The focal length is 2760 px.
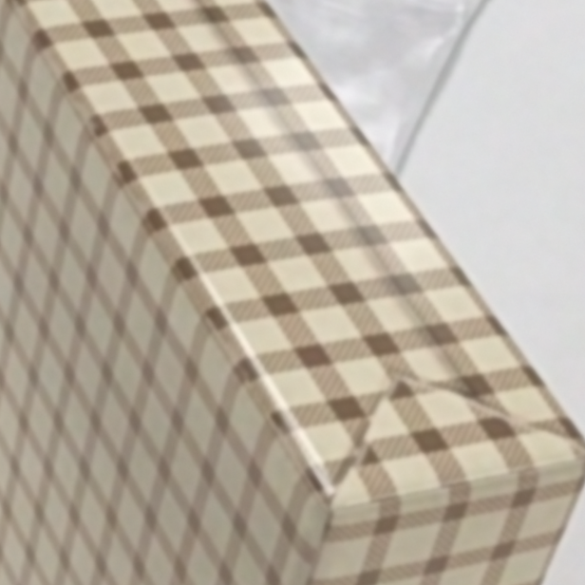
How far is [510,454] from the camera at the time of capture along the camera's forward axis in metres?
0.272

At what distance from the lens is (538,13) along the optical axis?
0.516m

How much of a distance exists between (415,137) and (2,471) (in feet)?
0.539

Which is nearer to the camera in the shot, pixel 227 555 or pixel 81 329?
pixel 227 555

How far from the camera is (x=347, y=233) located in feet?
0.954

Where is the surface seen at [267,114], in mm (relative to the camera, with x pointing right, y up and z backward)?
(-3, 19, -303)

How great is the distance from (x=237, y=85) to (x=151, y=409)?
0.039m

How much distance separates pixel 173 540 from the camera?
292 millimetres

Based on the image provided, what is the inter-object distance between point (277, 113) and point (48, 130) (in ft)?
0.083

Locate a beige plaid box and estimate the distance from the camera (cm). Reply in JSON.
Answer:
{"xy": [192, 259], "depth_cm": 28.3}

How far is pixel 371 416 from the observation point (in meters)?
0.271

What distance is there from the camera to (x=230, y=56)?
1.013 ft

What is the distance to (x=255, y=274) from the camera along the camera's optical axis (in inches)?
11.13

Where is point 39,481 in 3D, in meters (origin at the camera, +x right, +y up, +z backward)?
(-0.030, -0.022, -0.323)

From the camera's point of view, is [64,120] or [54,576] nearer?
[64,120]

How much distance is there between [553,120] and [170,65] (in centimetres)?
19.7

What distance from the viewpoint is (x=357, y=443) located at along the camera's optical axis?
0.268 metres
